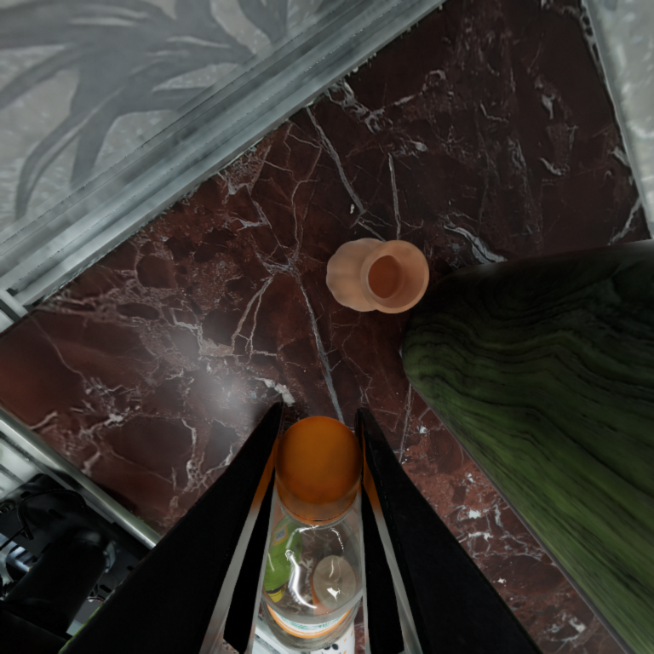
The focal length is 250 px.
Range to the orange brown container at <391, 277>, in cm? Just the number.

22.4

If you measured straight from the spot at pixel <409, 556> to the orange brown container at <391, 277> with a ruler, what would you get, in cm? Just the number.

20.2

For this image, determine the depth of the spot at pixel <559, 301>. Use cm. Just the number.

13.1

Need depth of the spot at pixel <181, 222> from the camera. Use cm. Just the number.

24.1

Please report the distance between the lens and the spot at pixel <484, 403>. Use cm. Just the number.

15.2

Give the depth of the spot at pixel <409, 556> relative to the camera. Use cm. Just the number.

4.7

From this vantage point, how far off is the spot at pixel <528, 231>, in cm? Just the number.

28.4

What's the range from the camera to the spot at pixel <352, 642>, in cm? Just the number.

33.2

